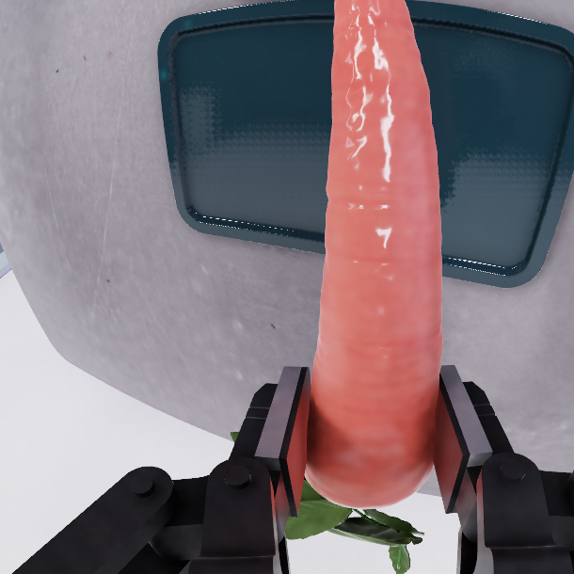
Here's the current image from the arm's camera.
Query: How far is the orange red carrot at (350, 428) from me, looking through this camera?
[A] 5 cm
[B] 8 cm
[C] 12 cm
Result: [B]
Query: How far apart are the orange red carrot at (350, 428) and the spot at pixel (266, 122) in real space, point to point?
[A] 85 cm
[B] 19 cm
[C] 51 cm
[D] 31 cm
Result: [B]
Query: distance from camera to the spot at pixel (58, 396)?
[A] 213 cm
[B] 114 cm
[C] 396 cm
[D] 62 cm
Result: [D]
